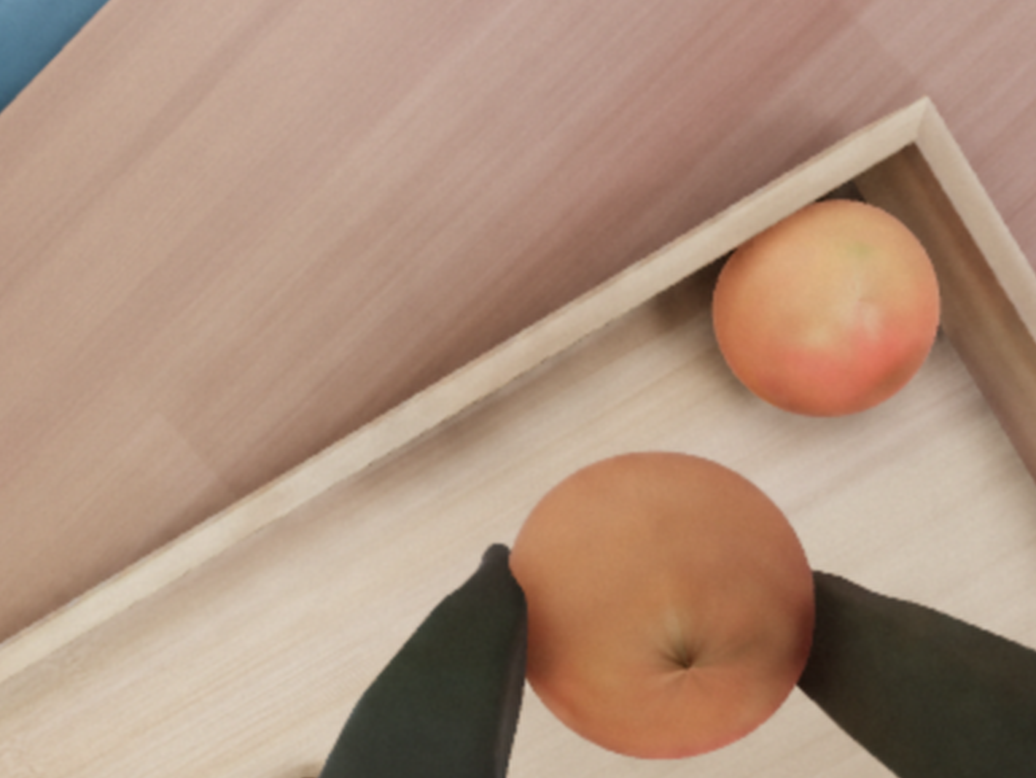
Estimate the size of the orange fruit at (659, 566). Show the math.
Actual size ≈ 5.0 cm
Edge pixels: (643, 452), (688, 758)
Apparent size = √((688 − 643)² + (758 − 452)²) = 309 px
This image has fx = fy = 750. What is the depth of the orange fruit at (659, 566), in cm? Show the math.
Distance from the camera = focal length × actual size / apparent size = 750 × 5.0 / 309 = 12.1 cm
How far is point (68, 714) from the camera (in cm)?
23.5
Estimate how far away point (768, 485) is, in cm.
21.7
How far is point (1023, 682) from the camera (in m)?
0.089
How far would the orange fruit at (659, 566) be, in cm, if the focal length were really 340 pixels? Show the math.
Distance from the camera = focal length × actual size / apparent size = 340 × 5.0 / 309 = 5.5 cm
